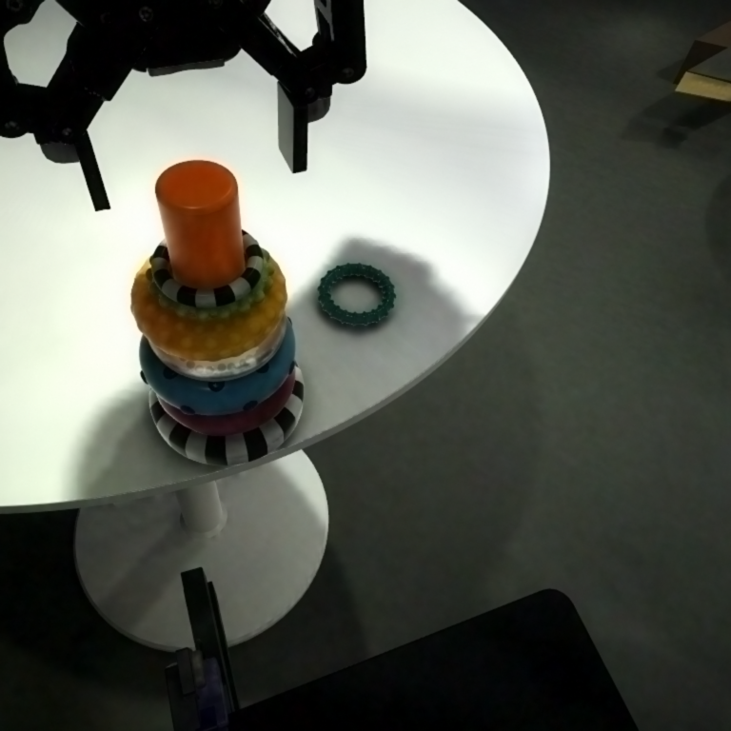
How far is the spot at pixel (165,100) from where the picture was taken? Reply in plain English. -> Depth: 66.7 cm.
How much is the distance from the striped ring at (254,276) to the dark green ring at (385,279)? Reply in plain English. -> Straight line: 19.9 cm.
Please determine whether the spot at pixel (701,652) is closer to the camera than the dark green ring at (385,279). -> Nope.
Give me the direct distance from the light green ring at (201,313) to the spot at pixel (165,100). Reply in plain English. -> Estimated: 41.7 cm.
